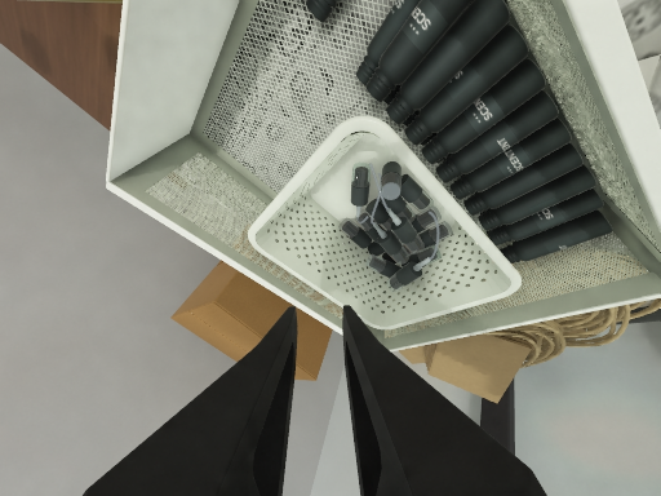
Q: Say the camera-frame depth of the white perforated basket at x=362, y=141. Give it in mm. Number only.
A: 240
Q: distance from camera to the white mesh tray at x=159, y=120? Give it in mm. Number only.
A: 205
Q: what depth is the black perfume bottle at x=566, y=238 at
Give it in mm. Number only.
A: 212
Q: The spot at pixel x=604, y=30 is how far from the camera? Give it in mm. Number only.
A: 89
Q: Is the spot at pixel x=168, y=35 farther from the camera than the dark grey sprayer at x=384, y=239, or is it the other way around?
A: dark grey sprayer at x=384, y=239
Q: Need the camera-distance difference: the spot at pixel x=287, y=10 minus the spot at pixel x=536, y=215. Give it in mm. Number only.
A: -31
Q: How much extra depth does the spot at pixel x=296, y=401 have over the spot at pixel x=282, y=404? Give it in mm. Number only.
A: 770
